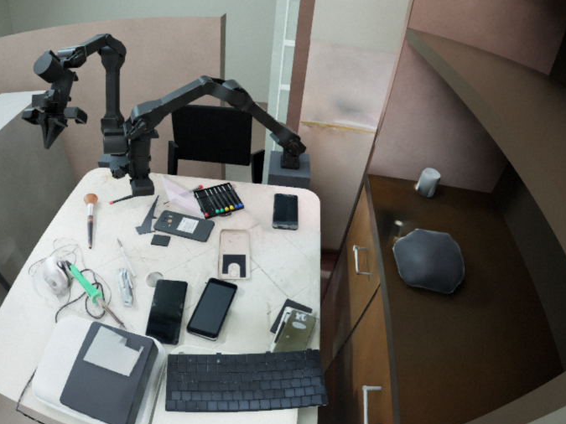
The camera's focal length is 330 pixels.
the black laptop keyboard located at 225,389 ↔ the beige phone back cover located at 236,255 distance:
35.6 centimetres
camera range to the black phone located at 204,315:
68.9 centimetres
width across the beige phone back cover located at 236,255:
7.9 centimetres
